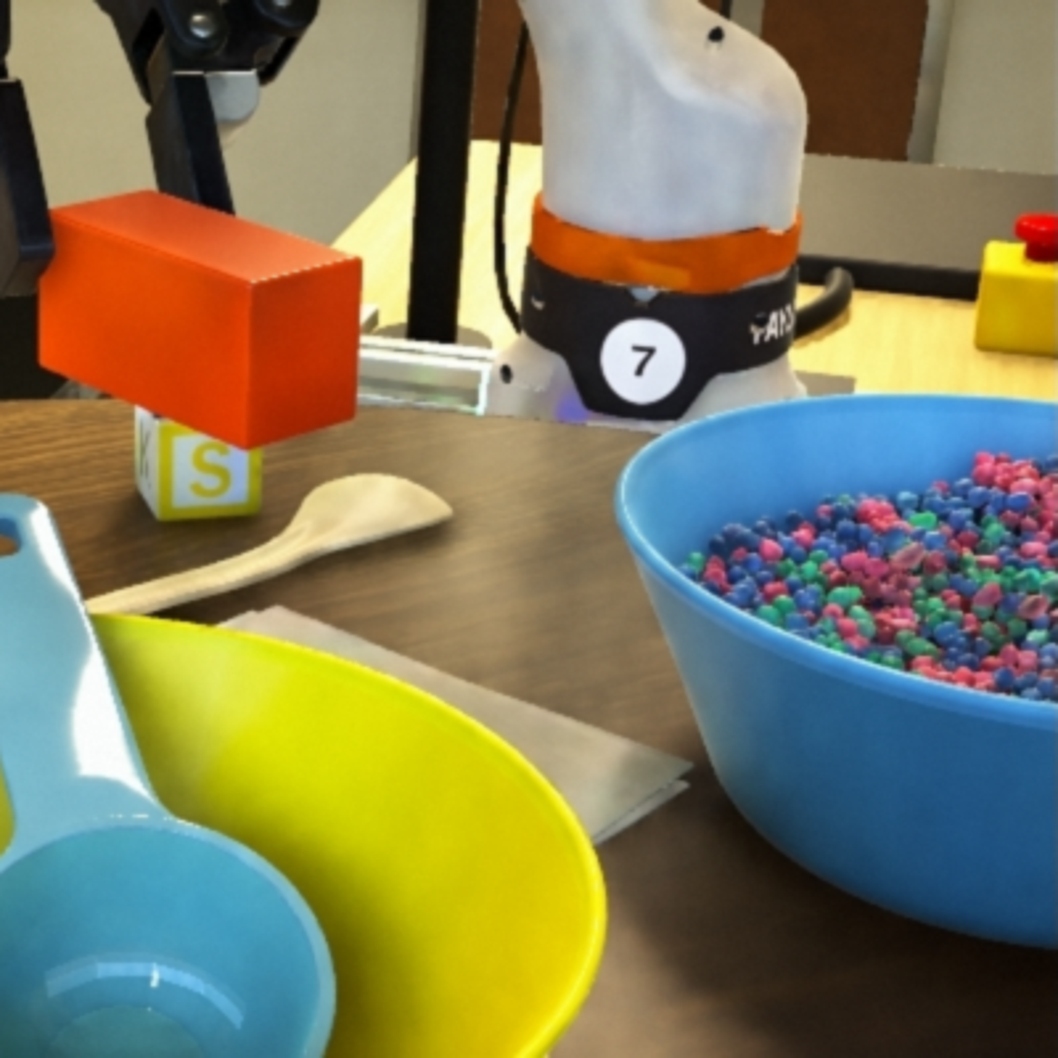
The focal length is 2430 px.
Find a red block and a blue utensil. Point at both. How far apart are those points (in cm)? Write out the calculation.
Red block: pixel (186, 321), depth ≈ 43.4 cm
Blue utensil: pixel (133, 890), depth ≈ 40.3 cm
Gap across the image ≈ 9.7 cm
Depth gap = 43.4 - 40.3 = 3.1 cm
Straight-line distance = √(gap across the image² + depth gap²) = √(9.7² + 3.1²) = 10.2 cm
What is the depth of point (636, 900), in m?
0.481
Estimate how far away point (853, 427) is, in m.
0.565
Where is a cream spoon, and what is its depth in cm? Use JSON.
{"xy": [313, 530], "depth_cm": 64.2}
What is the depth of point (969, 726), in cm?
42.1
